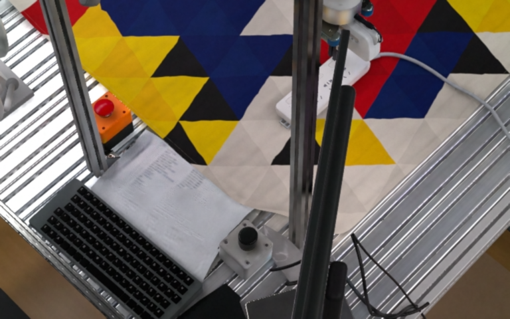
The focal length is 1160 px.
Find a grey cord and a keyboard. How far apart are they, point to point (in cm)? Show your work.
Grey cord: at (464, 91), depth ≈ 237.9 cm
Keyboard: at (88, 219), depth ≈ 222.0 cm
Gap in the image plane ≈ 79.1 cm
Depth gap = 237.9 - 222.0 = 15.9 cm
Total distance = √(gap in the image plane² + depth gap²) = √(79.1² + 15.9²) = 80.7 cm
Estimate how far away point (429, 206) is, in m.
2.255
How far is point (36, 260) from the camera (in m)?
3.028
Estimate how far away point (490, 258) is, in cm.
300.9
